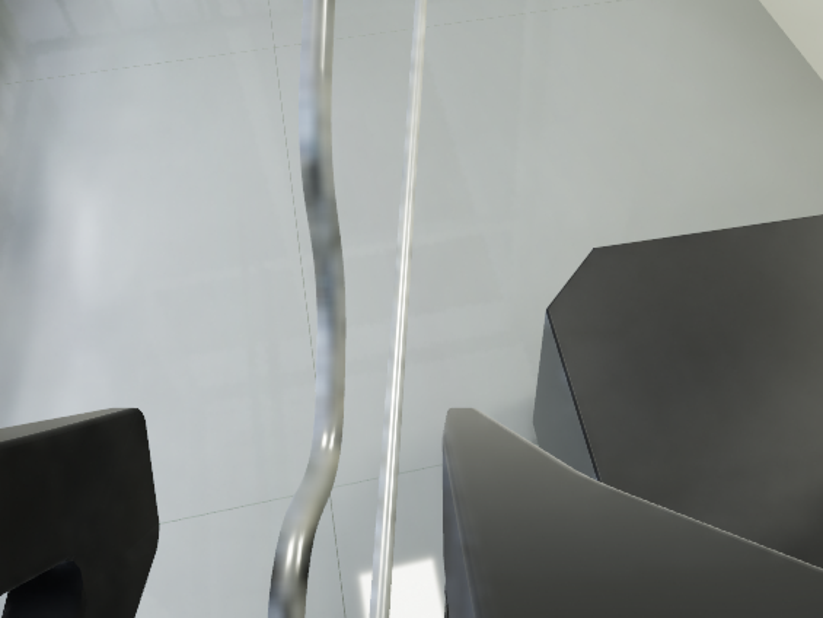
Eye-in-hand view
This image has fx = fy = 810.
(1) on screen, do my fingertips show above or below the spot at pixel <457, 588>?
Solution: In the image, the fingertips are above the spot at pixel <457, 588>.
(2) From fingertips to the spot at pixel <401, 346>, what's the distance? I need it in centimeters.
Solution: It's 5.3 cm.
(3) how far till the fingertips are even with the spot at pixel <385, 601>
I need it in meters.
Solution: I'd say 0.021 m.
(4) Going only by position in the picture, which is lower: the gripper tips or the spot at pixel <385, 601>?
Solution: The spot at pixel <385, 601> is lower in the picture.
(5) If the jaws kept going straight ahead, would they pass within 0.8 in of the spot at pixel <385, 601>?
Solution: Nope
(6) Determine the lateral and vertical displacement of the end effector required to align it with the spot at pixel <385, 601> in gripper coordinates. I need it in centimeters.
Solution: Shift 0.5 cm right and 3.2 cm down.
